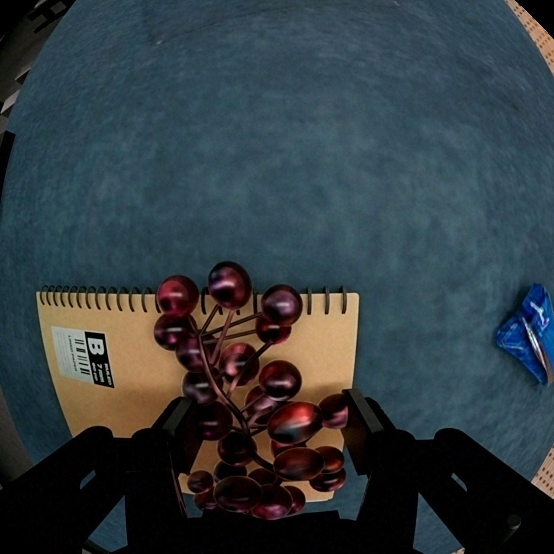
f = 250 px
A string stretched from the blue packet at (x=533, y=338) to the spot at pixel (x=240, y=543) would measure 196 mm.
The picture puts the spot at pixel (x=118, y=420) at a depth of 124 mm.
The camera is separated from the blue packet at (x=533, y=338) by 103 mm.
